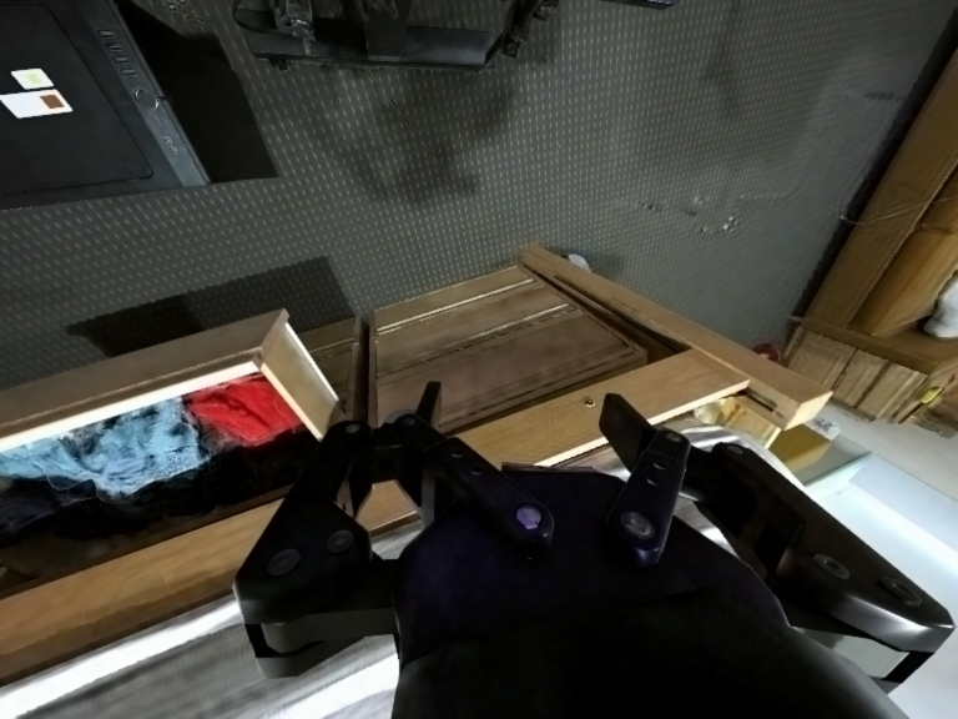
Q1. In which lateral direction, left or right, does pixel [393, 654] sit relative to the gripper?
A1. Left

Q2. Which side would I find pixel [570, 396] on relative to my fingers, left or right?
A2. Right

Q3. Vertical offset of pixel [570, 396] w.r.t. gripper axis, end-effector frame.
A3. Down by 17.5 centimeters

Q4. How far away from the fingertips is pixel [589, 463]?
A4. 34.0 centimeters

Q5. So how far away from us is pixel [393, 654] in this picture?
A5. 28.7 centimeters

